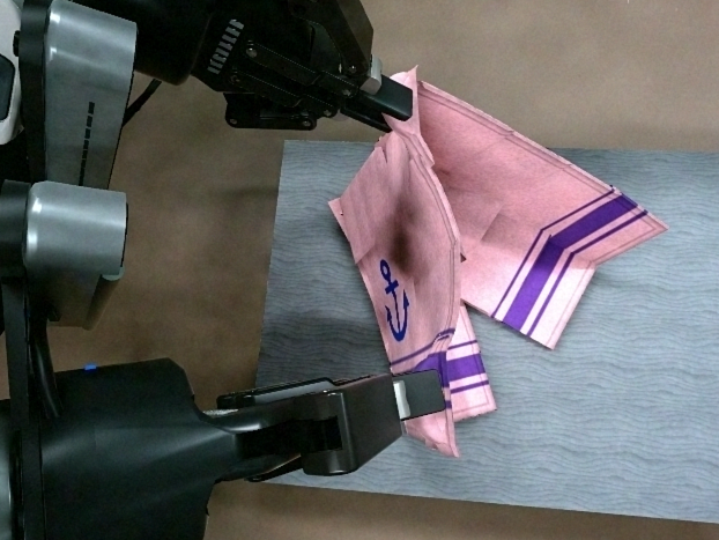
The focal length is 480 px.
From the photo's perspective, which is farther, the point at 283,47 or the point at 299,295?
the point at 299,295

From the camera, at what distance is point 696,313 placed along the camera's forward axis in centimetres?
46.8

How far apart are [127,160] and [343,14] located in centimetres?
53.0

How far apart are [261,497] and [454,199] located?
0.385 meters

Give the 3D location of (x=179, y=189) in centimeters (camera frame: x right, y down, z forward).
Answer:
(-23.8, -10.7, 63.4)

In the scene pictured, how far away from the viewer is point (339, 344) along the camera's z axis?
0.484 metres

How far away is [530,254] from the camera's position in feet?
1.536

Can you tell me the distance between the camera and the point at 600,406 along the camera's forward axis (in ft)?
1.486

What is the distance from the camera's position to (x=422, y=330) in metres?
0.346

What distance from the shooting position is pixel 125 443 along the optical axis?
5.98 inches

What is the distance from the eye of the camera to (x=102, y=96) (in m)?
0.165

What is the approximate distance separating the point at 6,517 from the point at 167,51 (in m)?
0.191

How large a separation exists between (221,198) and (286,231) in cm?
15.8

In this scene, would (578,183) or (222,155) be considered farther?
(222,155)

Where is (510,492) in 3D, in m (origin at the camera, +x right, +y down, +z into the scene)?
(0.138, 0.203, 0.440)

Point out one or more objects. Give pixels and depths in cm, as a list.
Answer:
- tea towel (417,253): 35.7 cm

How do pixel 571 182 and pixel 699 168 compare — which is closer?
pixel 571 182

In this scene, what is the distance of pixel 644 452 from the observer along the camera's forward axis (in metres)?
0.441
